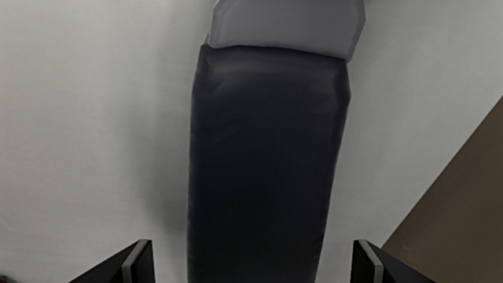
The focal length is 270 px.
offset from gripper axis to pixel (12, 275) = 15.7cm to the left, 4.2cm down
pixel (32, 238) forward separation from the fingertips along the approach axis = 1.3cm
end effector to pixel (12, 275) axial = 2.8cm
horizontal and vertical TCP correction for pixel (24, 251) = 13.7cm to the left, 1.7cm down
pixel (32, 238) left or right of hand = Left
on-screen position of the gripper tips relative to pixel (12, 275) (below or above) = Above
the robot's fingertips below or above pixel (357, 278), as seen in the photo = Above
